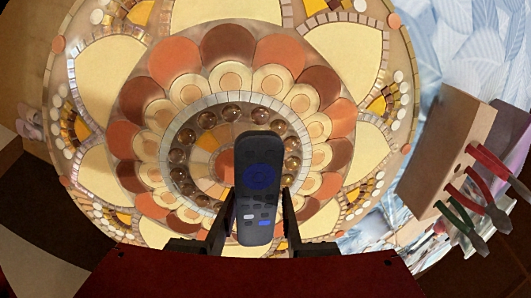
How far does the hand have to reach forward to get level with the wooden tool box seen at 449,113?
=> 1.9 inches
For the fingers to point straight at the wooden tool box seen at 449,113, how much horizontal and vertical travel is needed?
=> right: 10.3 inches, up: 3.6 inches
